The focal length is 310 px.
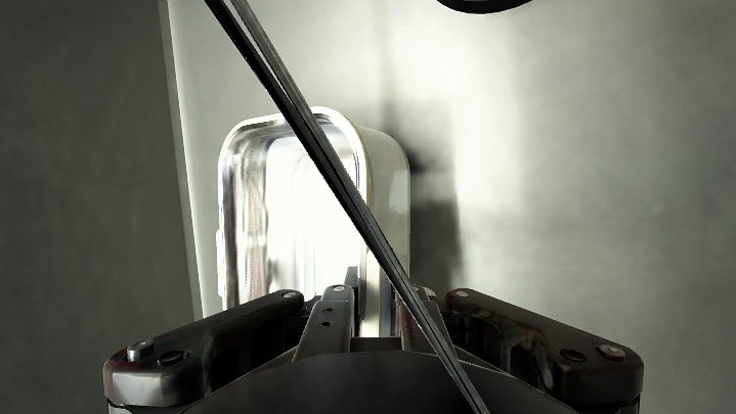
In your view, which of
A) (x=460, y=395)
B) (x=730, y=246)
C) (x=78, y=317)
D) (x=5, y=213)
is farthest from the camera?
(x=78, y=317)

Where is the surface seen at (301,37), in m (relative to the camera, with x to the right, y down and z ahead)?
(-0.051, -0.132, 0.239)

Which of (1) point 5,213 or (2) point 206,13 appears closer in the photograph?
(1) point 5,213

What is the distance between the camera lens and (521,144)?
16.6 cm

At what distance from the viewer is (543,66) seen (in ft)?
0.516

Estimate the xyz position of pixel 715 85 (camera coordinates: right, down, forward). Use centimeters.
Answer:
(14.6, -5.1, 12.5)

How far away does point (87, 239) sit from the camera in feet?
0.856

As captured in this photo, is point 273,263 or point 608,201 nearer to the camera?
point 608,201

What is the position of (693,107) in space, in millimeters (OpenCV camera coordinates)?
(141, -43, 129)

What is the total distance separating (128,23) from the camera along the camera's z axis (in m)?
0.294

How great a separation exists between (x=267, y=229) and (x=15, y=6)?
0.248 meters

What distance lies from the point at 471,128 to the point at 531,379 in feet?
0.428

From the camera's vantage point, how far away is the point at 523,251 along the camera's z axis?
17.0 centimetres

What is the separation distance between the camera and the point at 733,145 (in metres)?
0.124

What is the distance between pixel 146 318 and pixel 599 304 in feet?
1.169

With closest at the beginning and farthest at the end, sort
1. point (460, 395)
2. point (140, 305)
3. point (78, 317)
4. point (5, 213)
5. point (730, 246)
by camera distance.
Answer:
point (460, 395) < point (730, 246) < point (5, 213) < point (78, 317) < point (140, 305)

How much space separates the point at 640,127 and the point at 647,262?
0.063 meters

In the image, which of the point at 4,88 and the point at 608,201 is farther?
the point at 4,88

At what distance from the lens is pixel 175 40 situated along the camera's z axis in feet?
1.057

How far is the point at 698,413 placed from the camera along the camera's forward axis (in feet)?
0.450

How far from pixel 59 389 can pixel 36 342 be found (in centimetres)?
4.2

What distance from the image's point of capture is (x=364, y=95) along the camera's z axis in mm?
214

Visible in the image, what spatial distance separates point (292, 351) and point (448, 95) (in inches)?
6.36
